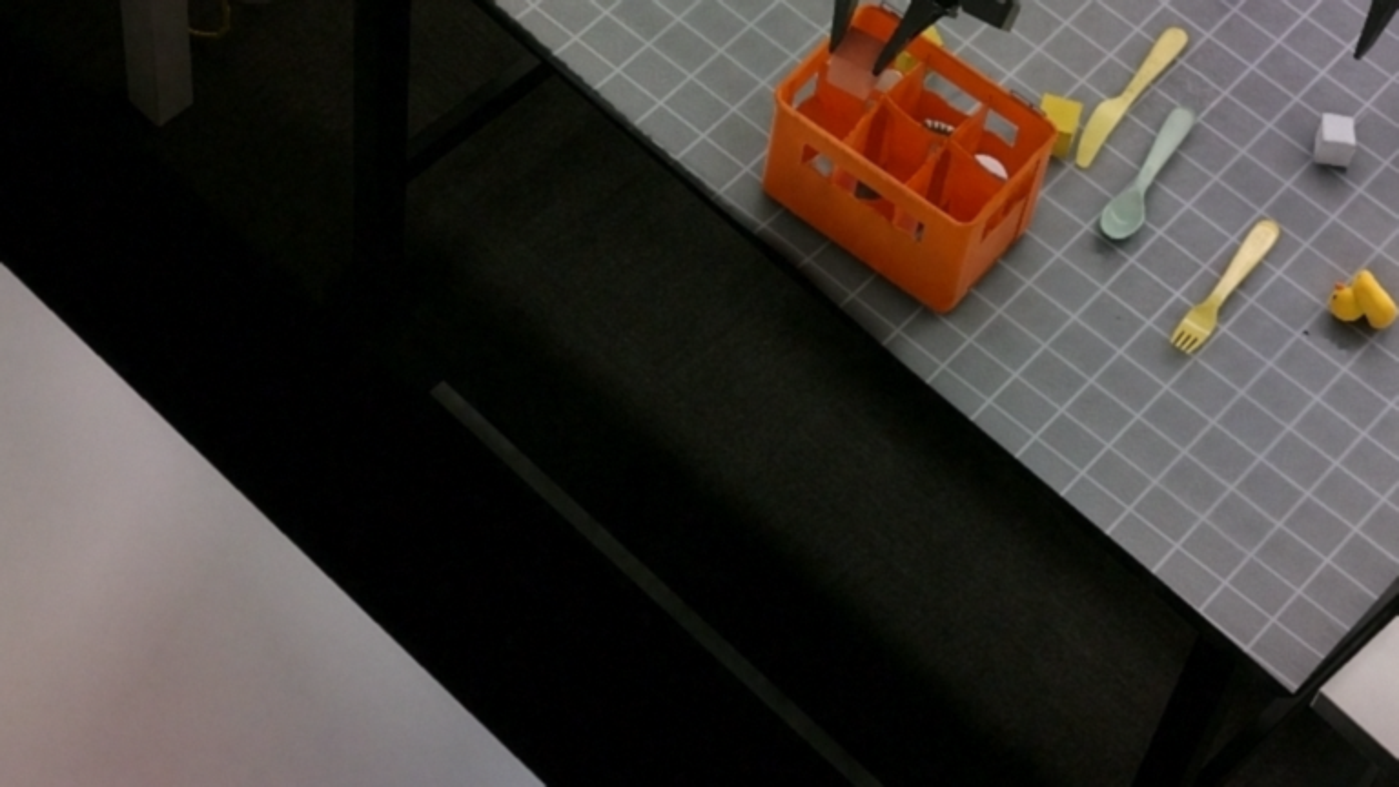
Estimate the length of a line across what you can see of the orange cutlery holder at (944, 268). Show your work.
True size: about 23.7 cm
Opposite edges: (790, 73), (1021, 233)
Apparent size = sqrt((1021 - 790)^2 + (233 - 73)^2) = 281 px
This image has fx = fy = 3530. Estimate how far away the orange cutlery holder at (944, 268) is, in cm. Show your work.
Depth = focal length * true size / apparent size = 3530 * 23.7 / 281 = 297.7 cm
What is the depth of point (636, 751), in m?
3.432
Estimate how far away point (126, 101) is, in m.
3.784
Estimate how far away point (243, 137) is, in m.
3.772
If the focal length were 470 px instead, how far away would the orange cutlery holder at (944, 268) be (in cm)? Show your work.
Depth = focal length * true size / apparent size = 470 * 23.7 / 281 = 39.6 cm
